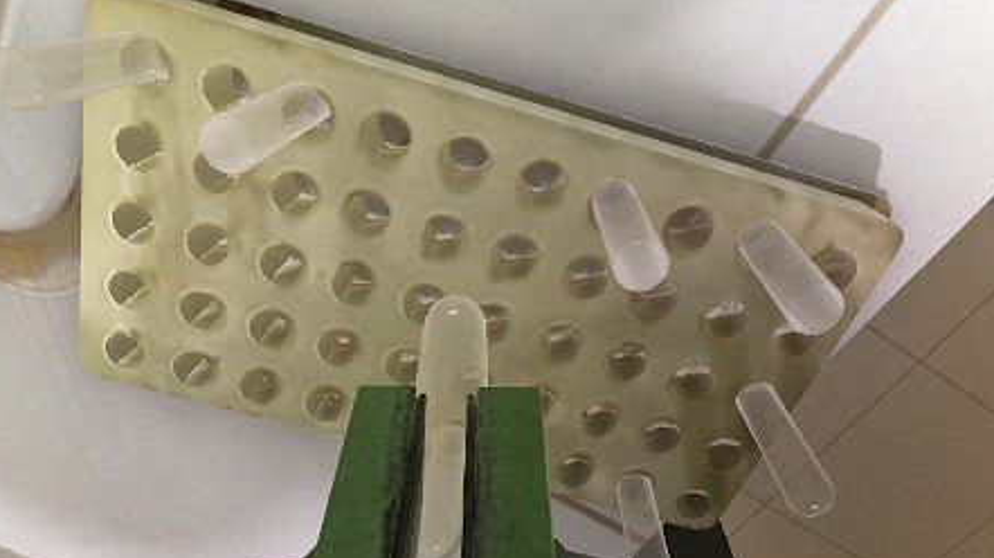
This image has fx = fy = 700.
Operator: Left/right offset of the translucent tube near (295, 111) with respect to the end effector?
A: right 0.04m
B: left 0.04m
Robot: B
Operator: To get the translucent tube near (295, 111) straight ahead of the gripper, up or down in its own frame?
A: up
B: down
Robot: A
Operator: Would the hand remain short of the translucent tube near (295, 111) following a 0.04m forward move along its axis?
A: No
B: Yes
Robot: B
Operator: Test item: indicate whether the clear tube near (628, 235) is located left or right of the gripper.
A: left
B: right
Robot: B
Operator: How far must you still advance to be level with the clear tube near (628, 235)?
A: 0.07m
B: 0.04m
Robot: A
